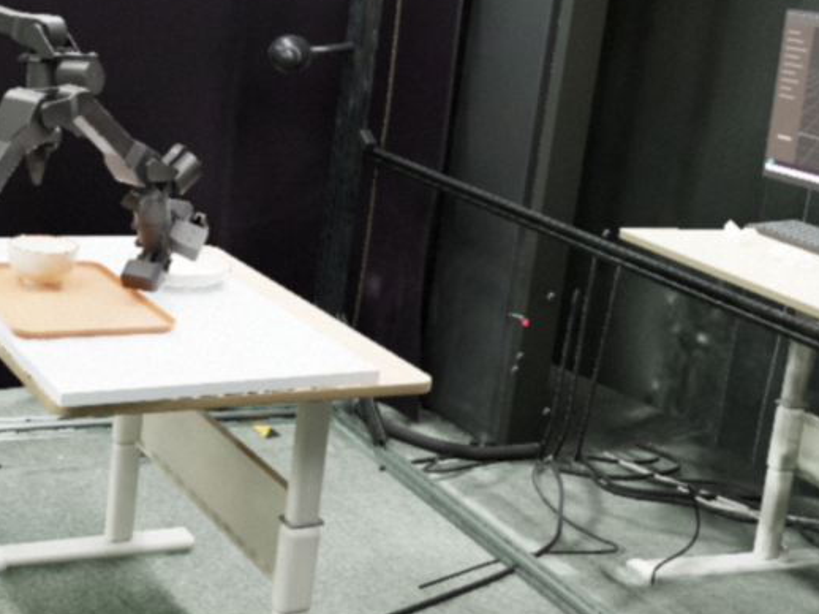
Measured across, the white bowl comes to 0.1 metres.
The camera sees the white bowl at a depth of 2.3 metres.
